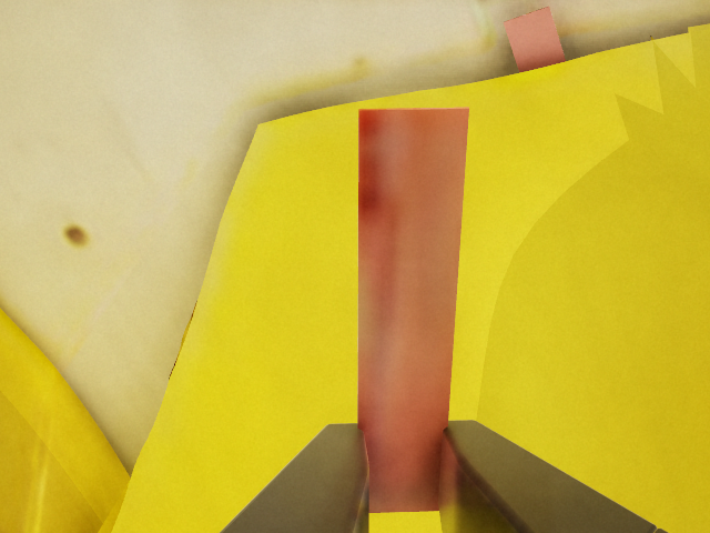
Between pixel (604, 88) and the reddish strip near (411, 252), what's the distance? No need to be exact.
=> About 0.12 metres
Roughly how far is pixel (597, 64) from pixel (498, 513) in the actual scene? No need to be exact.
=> About 0.14 metres
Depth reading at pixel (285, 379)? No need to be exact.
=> About 0.21 metres
